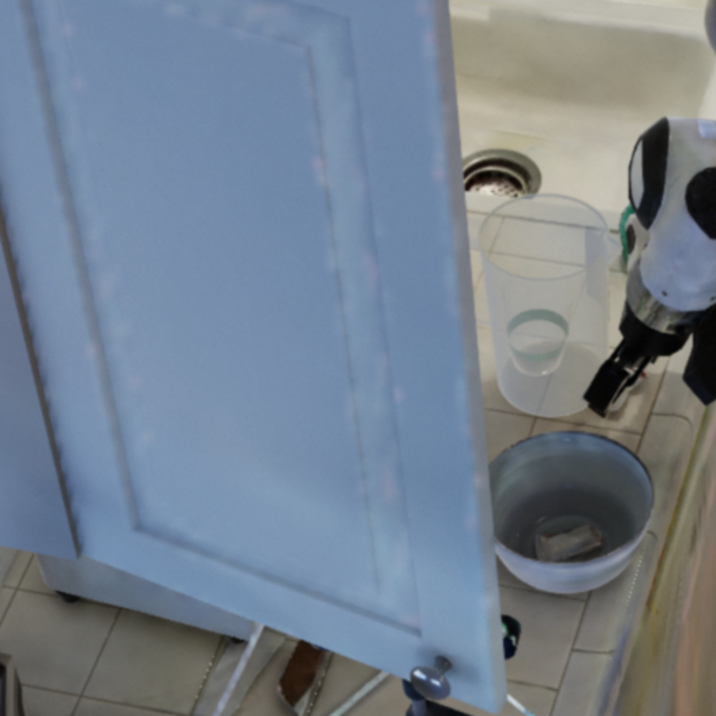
- Distance (the frosted plastic pitcher at (546,323), the cabinet at (218,356)) (meters): 0.9
- camera-to-silver wrapper at (572,548) distance (meters): 3.1
- depth reading for point (250,398) (meters): 2.2
- depth to the cabinet at (218,356) (meters): 2.2
- depth reading for the frosted plastic pitcher at (546,323) (meters): 3.1
- point (203,562) depth (from camera) (meters): 2.4
- Euclidean the silver wrapper at (572,548)–point (366,476) (meters): 0.9
- depth of point (128,21) (meters): 2.0
